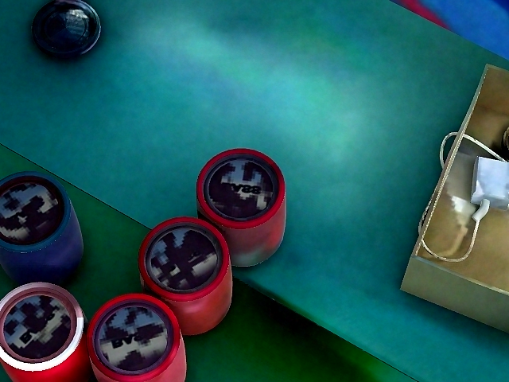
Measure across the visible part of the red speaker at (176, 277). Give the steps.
Physical size: about 7.4 cm
Edge pixels: (140, 282), (231, 270)
Size in the image = sqrt((231 - 140)^2 + (282 - 270)^2) = 92 px
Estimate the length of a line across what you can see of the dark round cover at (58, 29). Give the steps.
Physical size: about 6.6 cm
Edge pixels: (31, 29), (100, 29)
Size in the image = 100 - 31 = 69 px
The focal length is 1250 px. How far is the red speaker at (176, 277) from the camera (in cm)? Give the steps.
Depth = focal length * physical size / size in the image = 1250 * 7.4 / 92 = 100.5 cm
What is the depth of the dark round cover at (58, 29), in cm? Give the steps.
Depth = focal length * physical size / size in the image = 1250 * 6.6 / 69 = 119.6 cm
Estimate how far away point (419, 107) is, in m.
1.182
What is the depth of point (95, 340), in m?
0.995
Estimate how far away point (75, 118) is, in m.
1.181
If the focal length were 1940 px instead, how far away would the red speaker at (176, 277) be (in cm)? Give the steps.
Depth = focal length * physical size / size in the image = 1940 * 7.4 / 92 = 156.0 cm
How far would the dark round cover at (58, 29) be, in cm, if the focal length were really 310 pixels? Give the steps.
Depth = focal length * physical size / size in the image = 310 * 6.6 / 69 = 29.7 cm
